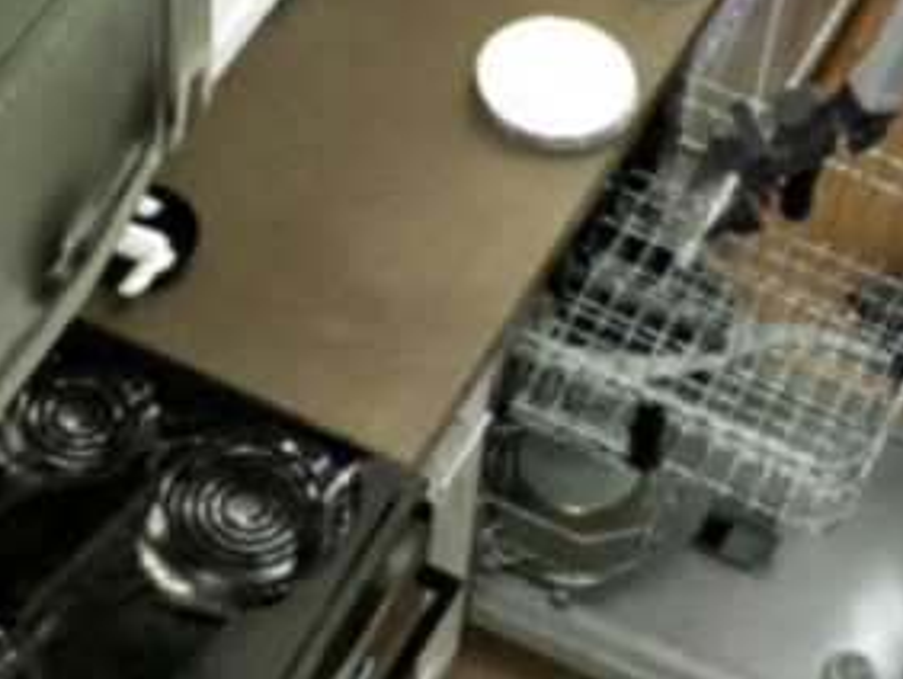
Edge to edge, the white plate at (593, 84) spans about 0.20 m.
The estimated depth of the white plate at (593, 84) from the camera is 4.33 m.
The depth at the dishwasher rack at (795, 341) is 4.55 m.
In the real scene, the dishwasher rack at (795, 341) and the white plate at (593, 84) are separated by 0.49 m, point to point.
